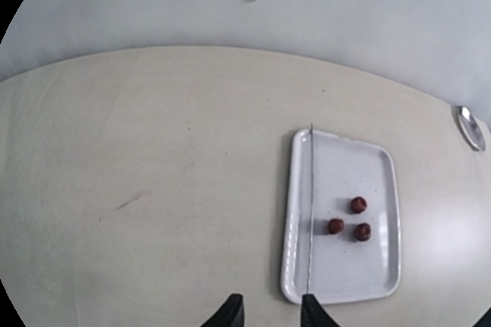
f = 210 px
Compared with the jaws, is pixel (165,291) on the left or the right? Left
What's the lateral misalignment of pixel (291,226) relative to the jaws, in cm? Right: 2.2 cm
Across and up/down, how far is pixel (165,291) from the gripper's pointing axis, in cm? Left: 13.7 cm, down: 8.2 cm
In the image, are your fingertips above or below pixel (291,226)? Below
